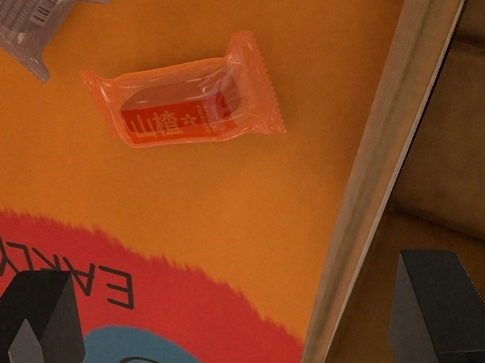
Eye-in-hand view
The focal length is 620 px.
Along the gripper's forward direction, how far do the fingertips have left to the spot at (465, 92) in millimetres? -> 123 mm
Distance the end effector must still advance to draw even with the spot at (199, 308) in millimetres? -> 183 mm
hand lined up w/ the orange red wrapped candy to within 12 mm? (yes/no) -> no
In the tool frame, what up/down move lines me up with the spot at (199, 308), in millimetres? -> down: 147 mm
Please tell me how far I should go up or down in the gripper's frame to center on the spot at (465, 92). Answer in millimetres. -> down: 11 mm
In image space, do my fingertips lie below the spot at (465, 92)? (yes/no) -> yes
